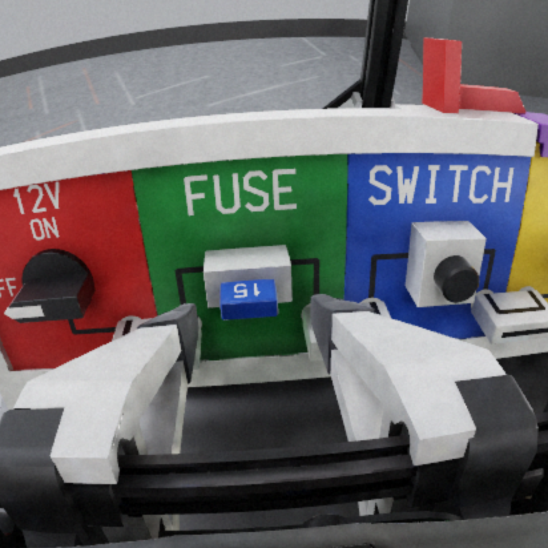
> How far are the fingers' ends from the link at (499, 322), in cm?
Roughly 10.6 cm
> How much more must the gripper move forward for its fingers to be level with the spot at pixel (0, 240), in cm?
Roughly 2.8 cm
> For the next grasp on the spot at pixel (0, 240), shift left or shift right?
Left
